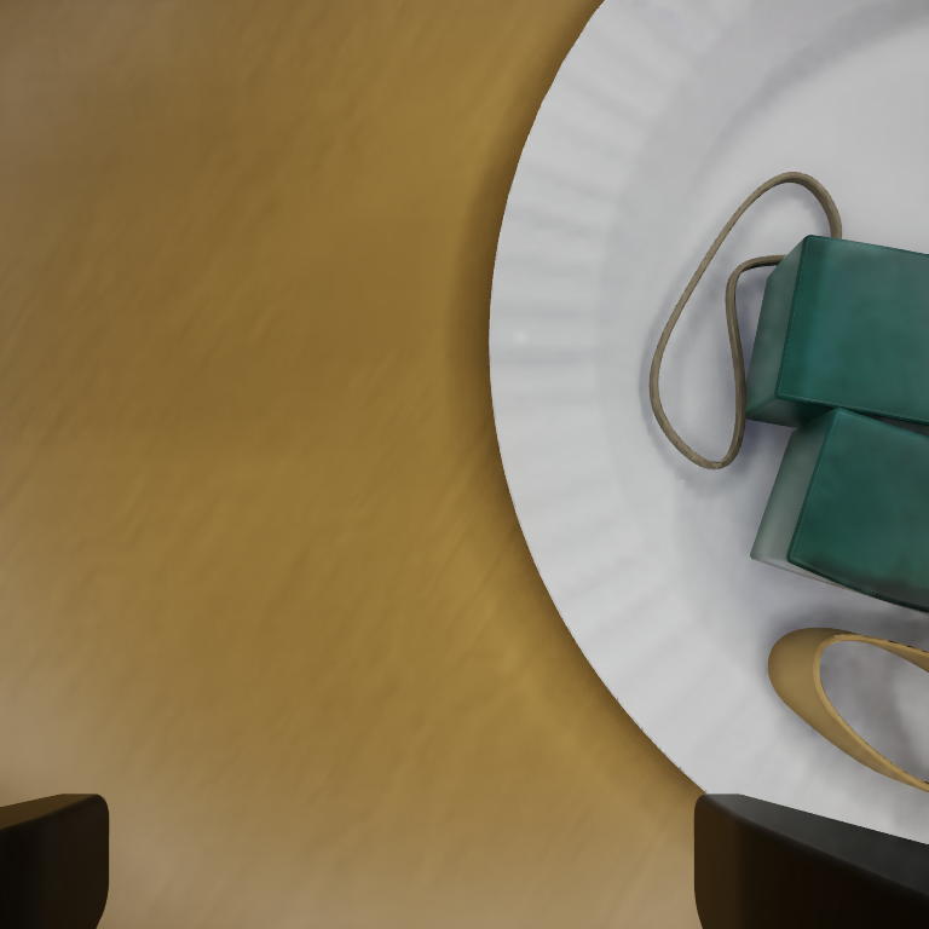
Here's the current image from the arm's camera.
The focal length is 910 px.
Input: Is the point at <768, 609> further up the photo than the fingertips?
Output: Yes.
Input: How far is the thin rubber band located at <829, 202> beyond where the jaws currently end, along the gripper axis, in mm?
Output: Roughly 102 mm.
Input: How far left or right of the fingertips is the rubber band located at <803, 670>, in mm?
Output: 68 mm right.
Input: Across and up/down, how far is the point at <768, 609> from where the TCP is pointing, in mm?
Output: 68 mm right and 9 mm up.
